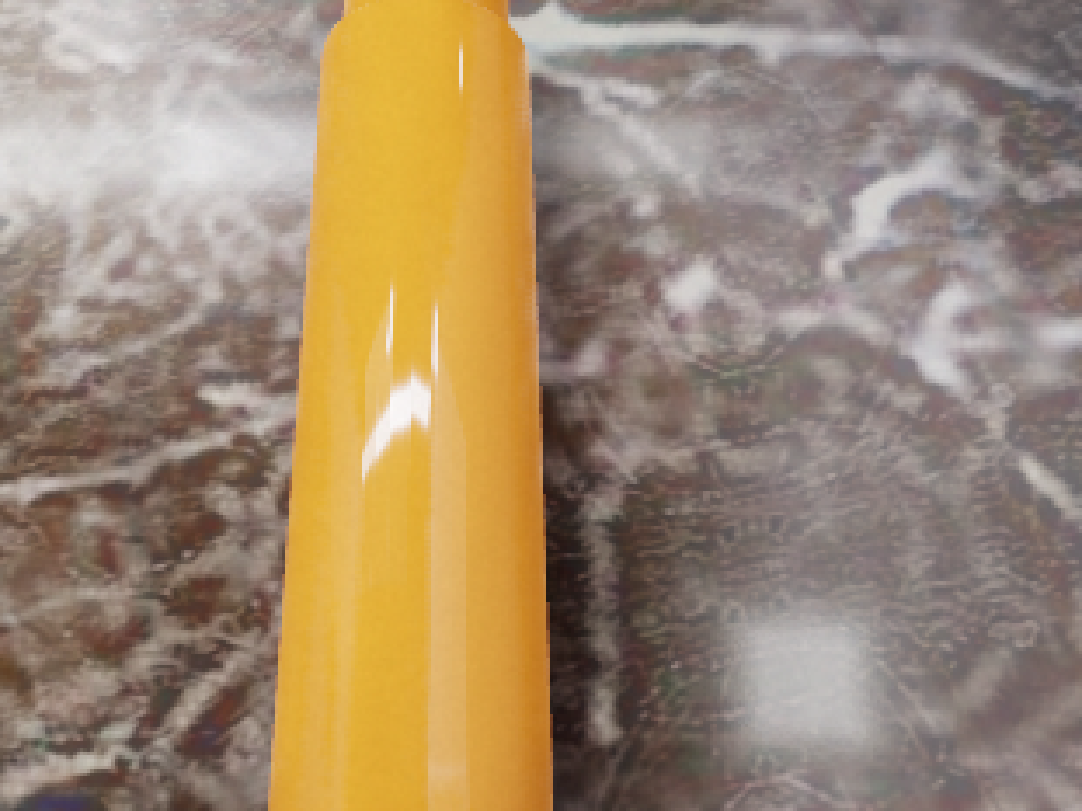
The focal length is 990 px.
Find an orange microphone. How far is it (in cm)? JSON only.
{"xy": [363, 690], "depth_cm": 10.8}
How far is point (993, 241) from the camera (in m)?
0.171
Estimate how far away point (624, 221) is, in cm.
17.4
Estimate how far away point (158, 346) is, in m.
0.172
